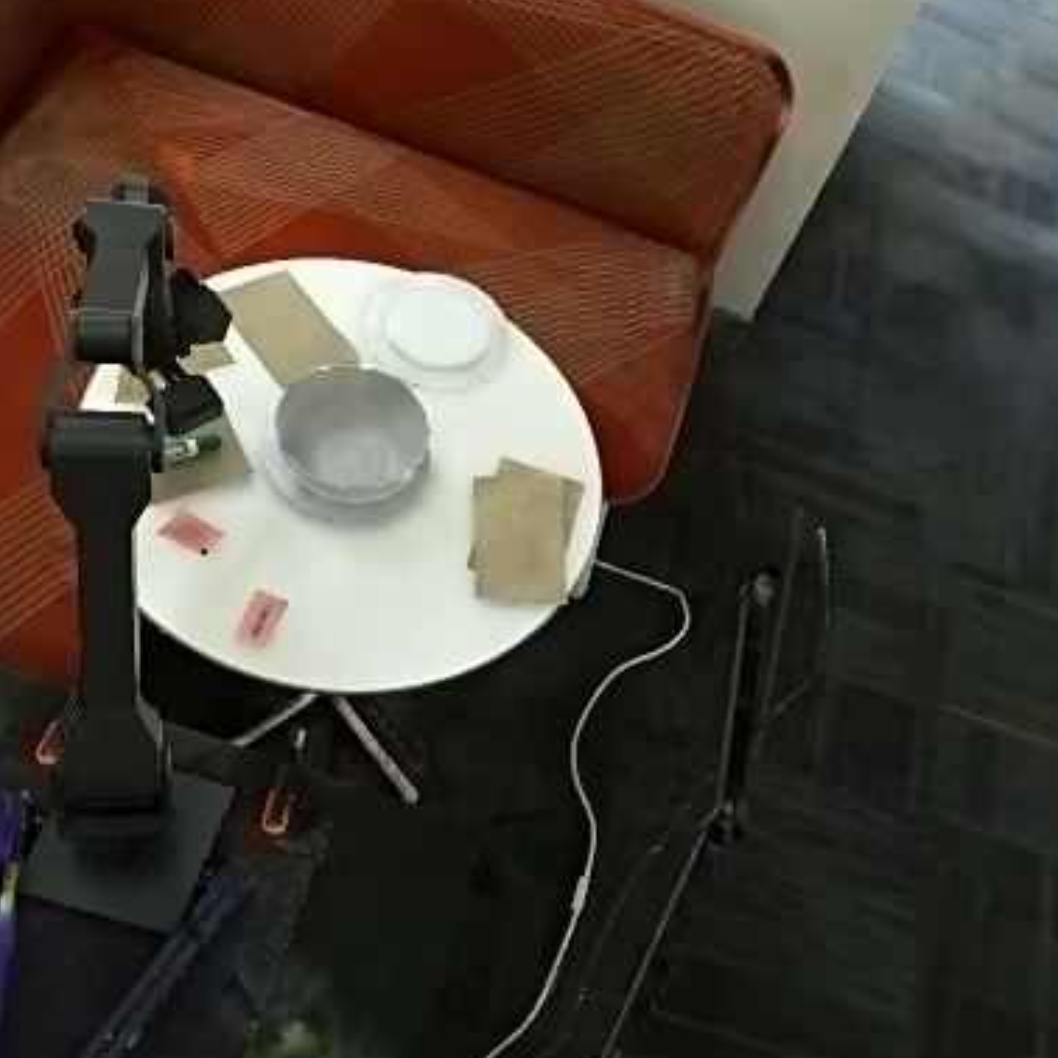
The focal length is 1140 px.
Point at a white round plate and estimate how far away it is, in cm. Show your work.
Location: (407, 326)
Opposite edges: (364, 333), (509, 333)
Size in the image = 509 - 364 = 145 px
Actual size ~ 18.5 cm
Depth = focal length * actual size / size in the image = 1140 * 18.5 / 145 = 145.4 cm
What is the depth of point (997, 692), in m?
2.31
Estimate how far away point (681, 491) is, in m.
2.34
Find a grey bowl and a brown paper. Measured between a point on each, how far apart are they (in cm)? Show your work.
Grey bowl: pixel (323, 432), depth ~ 134.0 cm
Brown paper: pixel (522, 508), depth ~ 136.1 cm
Difference in the image plane ~ 24.7 cm
Depth difference = 136.1 - 134.0 = 2.1 cm
Straight-line distance = sqrt(difference in the image plane**2 + depth difference**2) = sqrt(24.7**2 + 2.1**2) = 24.8 cm
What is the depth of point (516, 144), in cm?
193.2
